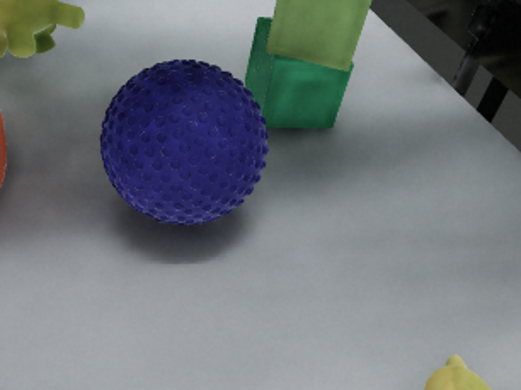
Looking at the picture, what's the actual width of the purple spiky ball? [millimeters] Leave out the unit. 81
